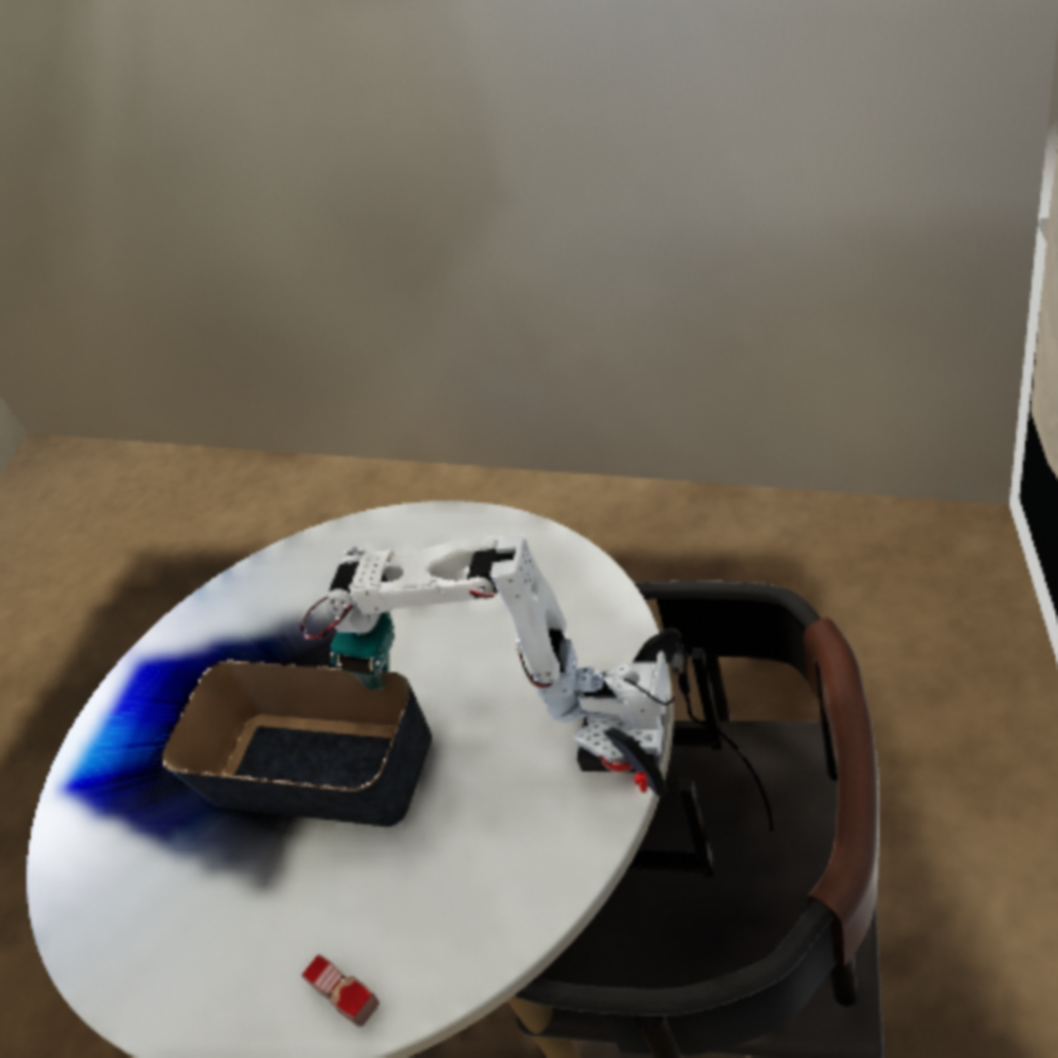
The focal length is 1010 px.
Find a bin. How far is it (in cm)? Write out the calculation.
Position in the image: (309, 724)
Opposite edges: (174, 725), (427, 754)
Size in the image = sqrt((427 - 174)^2 + (754 - 725)^2) = 255 px
Real size ≈ 26.7 cm
Depth = focal length * real size / size in the image = 1010 * 26.7 / 255 = 105.8 cm
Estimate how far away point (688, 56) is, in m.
1.69
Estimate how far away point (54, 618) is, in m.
2.57
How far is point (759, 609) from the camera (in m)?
1.19
